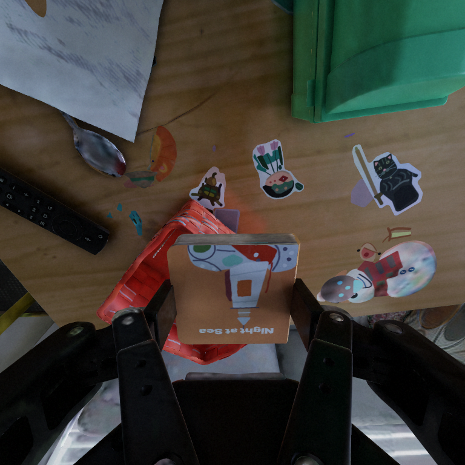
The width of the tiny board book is 68 mm.
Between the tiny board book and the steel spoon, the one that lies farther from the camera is the steel spoon.
